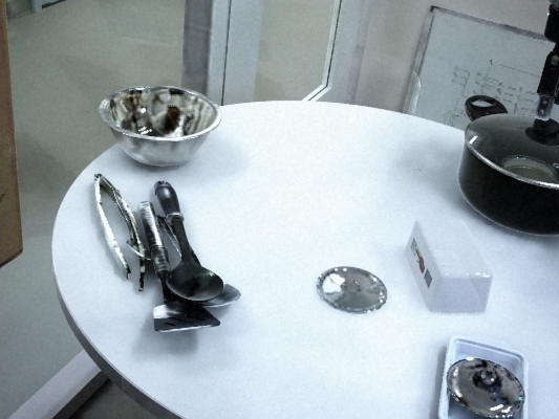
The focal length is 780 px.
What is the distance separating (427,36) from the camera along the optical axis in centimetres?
262.8

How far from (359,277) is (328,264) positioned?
1.94 inches

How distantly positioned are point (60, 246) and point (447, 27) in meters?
1.862

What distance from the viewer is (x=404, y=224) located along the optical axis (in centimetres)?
122.5

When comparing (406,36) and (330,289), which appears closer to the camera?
(330,289)

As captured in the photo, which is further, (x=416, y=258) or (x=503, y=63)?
(x=503, y=63)

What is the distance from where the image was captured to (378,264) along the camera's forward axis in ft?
3.706

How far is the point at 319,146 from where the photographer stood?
1.409 meters

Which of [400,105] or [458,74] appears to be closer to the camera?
[458,74]

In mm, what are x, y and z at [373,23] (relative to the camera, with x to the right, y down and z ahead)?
(330, -651, 2708)

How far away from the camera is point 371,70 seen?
2794 mm

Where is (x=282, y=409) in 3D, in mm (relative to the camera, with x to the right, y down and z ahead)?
(4, 227, 881)

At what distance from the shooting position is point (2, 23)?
0.618 metres

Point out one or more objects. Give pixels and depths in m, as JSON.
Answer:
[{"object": "large black pot", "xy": [491, 183], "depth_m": 1.210}, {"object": "slotted turner", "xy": [176, 313], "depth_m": 0.952}, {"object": "black kitchen utensil", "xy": [185, 269], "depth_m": 1.044}, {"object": "steel mixing bowl", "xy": [153, 117], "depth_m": 1.368}]

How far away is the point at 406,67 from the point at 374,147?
1380mm

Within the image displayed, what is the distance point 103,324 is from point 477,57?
6.405ft

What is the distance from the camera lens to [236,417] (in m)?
0.863

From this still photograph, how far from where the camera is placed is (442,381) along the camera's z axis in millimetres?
945
